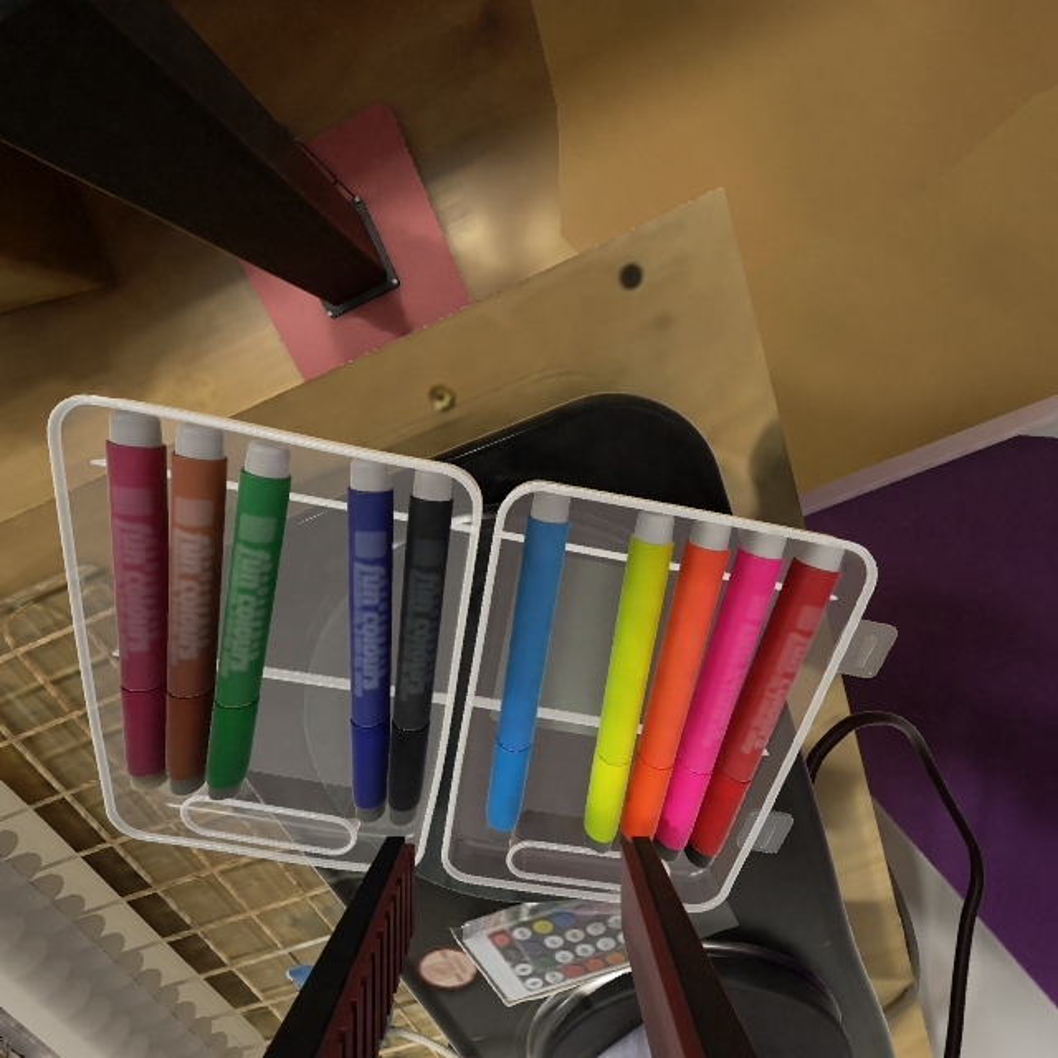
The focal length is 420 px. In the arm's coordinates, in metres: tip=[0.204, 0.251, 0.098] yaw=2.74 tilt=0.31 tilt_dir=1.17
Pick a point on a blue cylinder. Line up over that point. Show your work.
Blue cylinder: at (514, 774)
Spot straight below the gripper: (520, 784)
Error right in the image: about -0.001 m
Error up in the image: about 0.006 m
Image right, in the arm's axes = (cos(yaw), sin(yaw)) = (cos(2.74), sin(2.74)) = (-0.920, 0.391)
Image up, in the arm's axes = (-sin(yaw), cos(yaw)) = (-0.391, -0.920)
Move = error right * image right + error up * image up = -0.001 * (-0.920, 0.391) + 0.006 * (-0.391, -0.920) = (-0.001, -0.006) m
Goal = tip + move = (0.204, 0.251) + (-0.001, -0.006) = (0.203, 0.245) m
Distance to move = sqrt((-0.001)^2 + (-0.006)^2) = 0.006 m
Lined up already (within 0.02 m)? 0.006 < 0.02, so yes
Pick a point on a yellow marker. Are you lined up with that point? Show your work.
Yellow marker: at (619, 716)
Spot straight below the gripper: (520, 784)
Error right in the image: about 0.030 m
Error up in the image: about 0.027 m
Image right, in the arm's axes = (cos(yaw), sin(yaw)) = (cos(2.74), sin(2.74)) = (-0.920, 0.391)
Image up, in the arm's axes = (-sin(yaw), cos(yaw)) = (-0.391, -0.920)
Move = error right * image right + error up * image up = 0.030 * (-0.920, 0.391) + 0.027 * (-0.391, -0.920) = (-0.038, -0.013) m
Goal = tip + move = (0.204, 0.251) + (-0.038, -0.013) = (0.166, 0.238) m
Distance to move = sqrt((-0.038)^2 + (-0.013)^2) = 0.040 m
Lined up (within 0.02 m)? 0.040 >= 0.02, so no
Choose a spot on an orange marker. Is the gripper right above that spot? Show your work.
Orange marker: at (693, 566)
Spot straight below the gripper: (520, 784)
Error right in the image: about 0.048 m
Error up in the image: about 0.075 m
Image right, in the arm's axes = (cos(yaw), sin(yaw)) = (cos(2.74), sin(2.74)) = (-0.920, 0.391)
Image up, in the arm's axes = (-sin(yaw), cos(yaw)) = (-0.391, -0.920)
Move = error right * image right + error up * image up = 0.048 * (-0.920, 0.391) + 0.075 * (-0.391, -0.920) = (-0.073, -0.050) m
Goal = tip + move = (0.204, 0.251) + (-0.073, -0.050) = (0.131, 0.201) m
Distance to move = sqrt((-0.073)^2 + (-0.050)^2) = 0.088 m
Lined up (within 0.02 m)? 0.088 >= 0.02, so no
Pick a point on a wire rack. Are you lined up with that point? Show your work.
Wire rack: at (17, 744)
Spot straight below the gripper: (520, 784)
Error right in the image: about -0.237 m
Error up in the image: about -0.036 m, after correcting for the viewing angle (in raw pixels, the point is above the landing spot)
Image right, in the arm's axes = (cos(yaw), sin(yaw)) = (cos(2.74), sin(2.74)) = (-0.920, 0.391)
Image up, in the arm's axes = (-sin(yaw), cos(yaw)) = (-0.391, -0.920)
Move = error right * image right + error up * image up = -0.237 * (-0.920, 0.391) + (-0.036) * (-0.391, -0.920) = (0.232, -0.060) m
Goal = tip + move = (0.204, 0.251) + (0.232, -0.060) = (0.436, 0.191) m
Distance to move = sqrt(0.232^2 + (-0.060)^2) = 0.240 m
Lined up (within 0.02 m)? 0.240 >= 0.02, so no
